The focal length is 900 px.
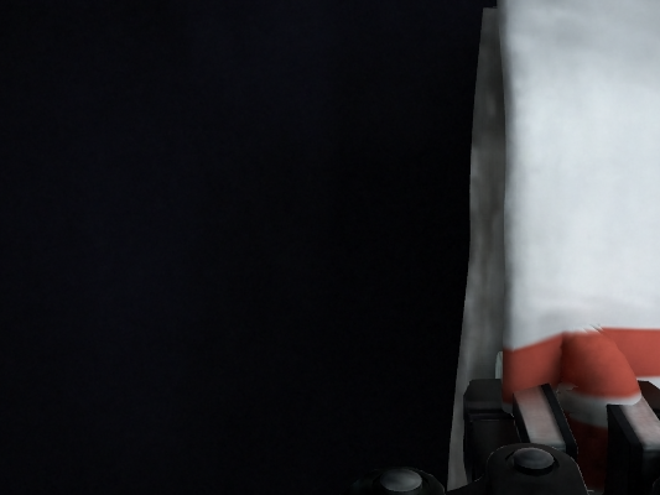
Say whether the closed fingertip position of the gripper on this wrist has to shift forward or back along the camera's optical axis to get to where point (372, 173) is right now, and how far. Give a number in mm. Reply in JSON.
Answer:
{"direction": "forward", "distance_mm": 34}

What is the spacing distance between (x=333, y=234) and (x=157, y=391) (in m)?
0.051

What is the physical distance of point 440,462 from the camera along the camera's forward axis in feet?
0.768

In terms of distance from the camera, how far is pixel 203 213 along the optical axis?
0.578 feet

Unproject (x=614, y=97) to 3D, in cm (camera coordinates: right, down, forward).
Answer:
(4.6, -2.4, 14.7)

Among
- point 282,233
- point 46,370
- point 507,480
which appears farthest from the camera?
point 282,233

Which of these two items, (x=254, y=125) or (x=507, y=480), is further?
(x=254, y=125)

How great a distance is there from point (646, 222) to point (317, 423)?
0.091 m

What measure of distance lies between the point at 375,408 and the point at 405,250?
3.9 centimetres

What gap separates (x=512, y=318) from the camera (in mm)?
144

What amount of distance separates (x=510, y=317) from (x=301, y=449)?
80 mm

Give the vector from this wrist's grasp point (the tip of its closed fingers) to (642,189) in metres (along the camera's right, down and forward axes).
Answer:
(0.012, -0.038, -0.016)

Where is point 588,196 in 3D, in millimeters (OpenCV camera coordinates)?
(42, -8, 146)

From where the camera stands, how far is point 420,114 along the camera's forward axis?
0.205m

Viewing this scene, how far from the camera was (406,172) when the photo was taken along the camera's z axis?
0.206 meters

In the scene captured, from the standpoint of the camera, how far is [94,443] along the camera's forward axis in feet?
0.577

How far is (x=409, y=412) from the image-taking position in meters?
0.224

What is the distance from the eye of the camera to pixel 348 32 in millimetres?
189

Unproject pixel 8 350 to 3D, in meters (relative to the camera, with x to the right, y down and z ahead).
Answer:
(-0.058, 0.019, 0.161)

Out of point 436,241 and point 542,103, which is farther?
point 436,241

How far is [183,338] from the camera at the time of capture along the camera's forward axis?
179 mm

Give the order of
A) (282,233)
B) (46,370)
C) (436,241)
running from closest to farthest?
1. (46,370)
2. (282,233)
3. (436,241)

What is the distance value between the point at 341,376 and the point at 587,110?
0.091 m

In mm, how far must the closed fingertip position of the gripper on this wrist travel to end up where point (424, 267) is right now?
57

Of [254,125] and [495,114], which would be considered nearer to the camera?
[495,114]
